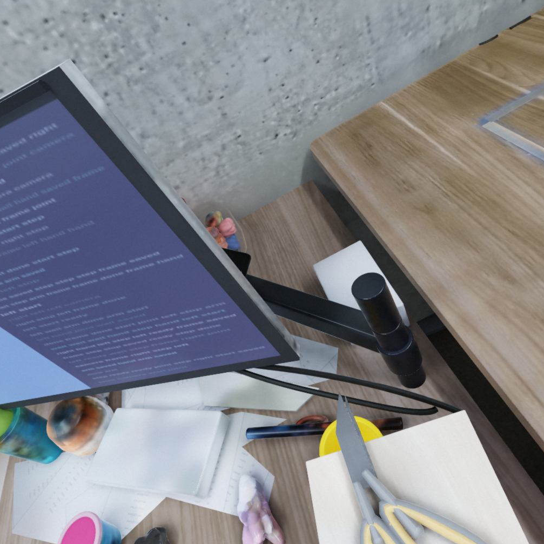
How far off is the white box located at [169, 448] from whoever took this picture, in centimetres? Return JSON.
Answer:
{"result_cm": 60.3}
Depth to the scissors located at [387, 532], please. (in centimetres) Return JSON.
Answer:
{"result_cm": 29.1}
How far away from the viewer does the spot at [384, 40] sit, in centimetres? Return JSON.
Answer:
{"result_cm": 78.4}
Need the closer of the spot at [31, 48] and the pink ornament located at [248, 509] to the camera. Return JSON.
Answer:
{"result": "pink ornament located at [248, 509]"}
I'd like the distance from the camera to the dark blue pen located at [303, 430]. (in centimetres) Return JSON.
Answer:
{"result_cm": 53.7}
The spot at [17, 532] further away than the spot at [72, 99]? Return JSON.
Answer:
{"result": true}
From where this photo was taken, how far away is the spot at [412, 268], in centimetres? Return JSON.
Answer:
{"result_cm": 55.5}
